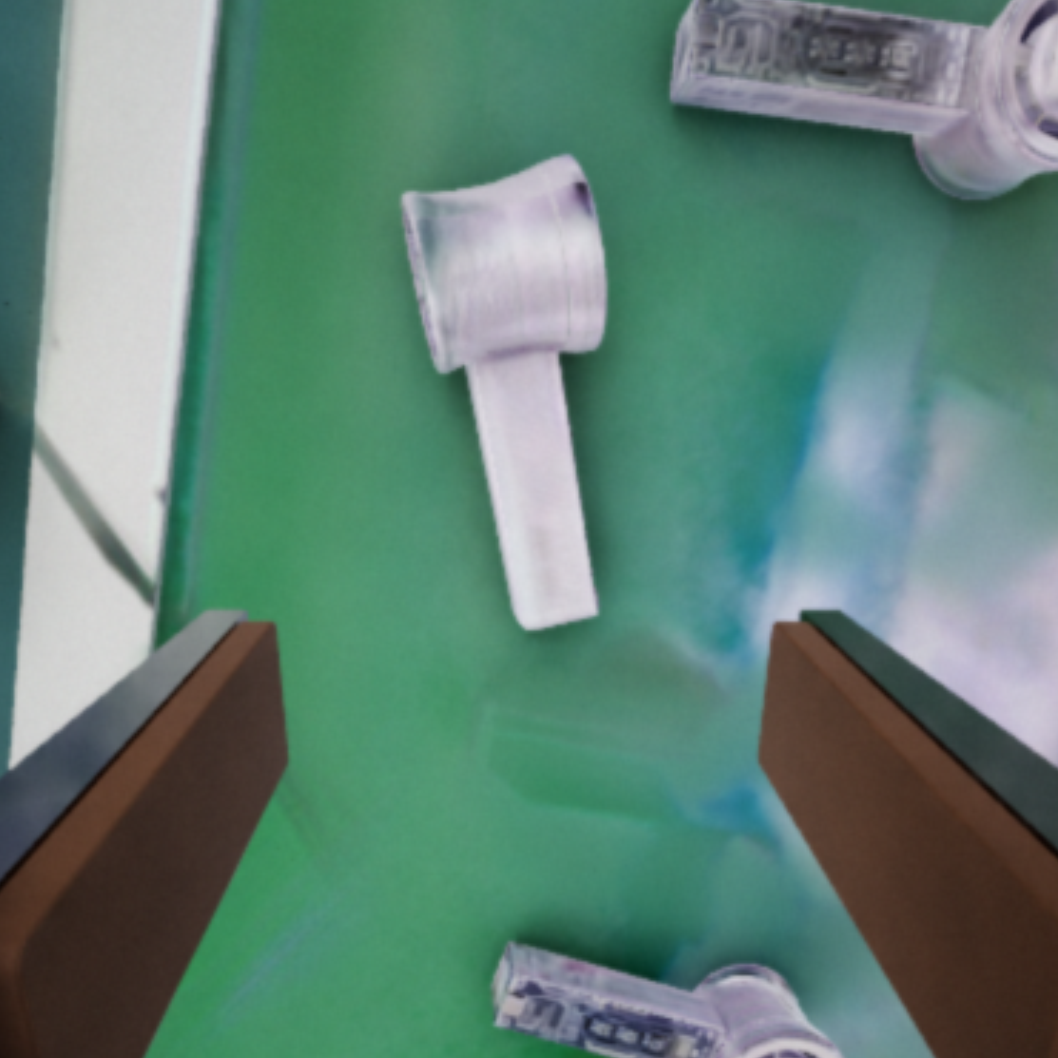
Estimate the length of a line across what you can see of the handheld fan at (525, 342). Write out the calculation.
Physical size ≈ 14.4 cm
Edges: (490, 183), (587, 617)
Apparent size = √((587 - 490)² + (617 - 183)²) = 445 px
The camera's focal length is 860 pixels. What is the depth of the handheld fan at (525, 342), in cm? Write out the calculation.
Distance from the camera = focal length · physical size / apparent size = 860 · 14.4 / 445 = 27.8 cm
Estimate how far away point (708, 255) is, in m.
0.32
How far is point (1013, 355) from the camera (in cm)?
35.0
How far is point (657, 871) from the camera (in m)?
0.38
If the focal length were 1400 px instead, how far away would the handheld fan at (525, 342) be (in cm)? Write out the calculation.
Distance from the camera = focal length · physical size / apparent size = 1400 · 14.4 / 445 = 45.3 cm
